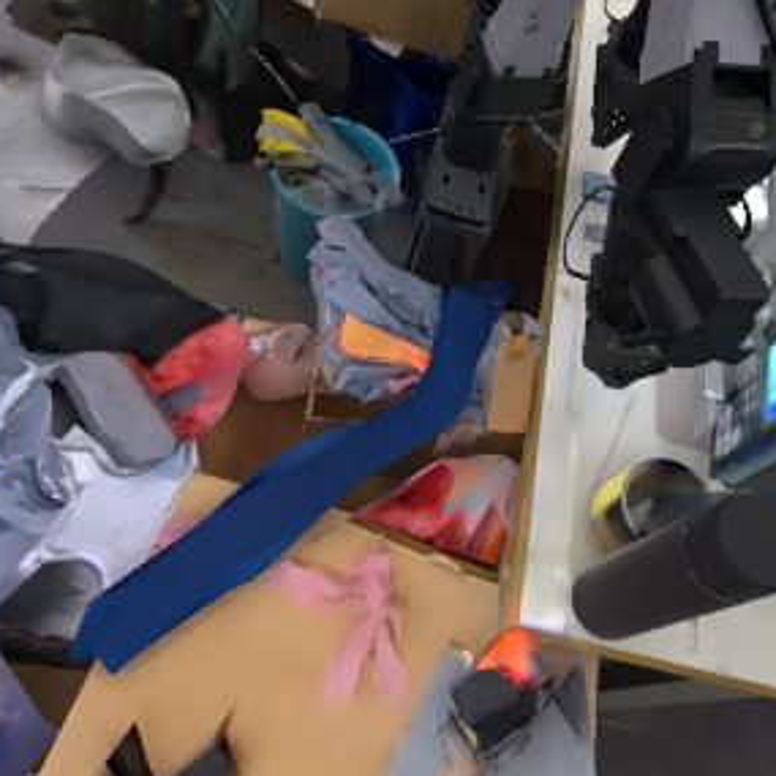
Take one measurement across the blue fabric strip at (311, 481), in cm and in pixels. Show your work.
True size: about 44.6 cm
Opposite edges: (108, 669), (481, 326)
Apparent size = sqrt((481 - 108)^2 + (669 - 326)^2) = 507 px
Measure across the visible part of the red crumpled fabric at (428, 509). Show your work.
True size: about 13.3 cm
Opposite edges: (375, 503), (514, 521)
Apparent size = sqrt((514 - 375)^2 + (521 - 503)^2) = 140 px
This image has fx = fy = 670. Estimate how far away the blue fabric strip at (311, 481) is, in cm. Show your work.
Distance = focal length * true size / apparent size = 670 * 44.6 / 507 = 58.9 cm
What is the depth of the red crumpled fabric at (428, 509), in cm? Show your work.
Distance = focal length * true size / apparent size = 670 * 13.3 / 140 = 63.6 cm
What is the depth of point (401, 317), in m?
0.679
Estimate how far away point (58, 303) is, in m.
0.736
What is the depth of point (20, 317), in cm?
72.8
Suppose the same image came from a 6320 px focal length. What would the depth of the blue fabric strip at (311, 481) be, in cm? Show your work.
Distance = focal length * true size / apparent size = 6320 * 44.6 / 507 = 556.0 cm
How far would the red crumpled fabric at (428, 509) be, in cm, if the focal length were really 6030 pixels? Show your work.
Distance = focal length * true size / apparent size = 6030 * 13.3 / 140 = 572.9 cm
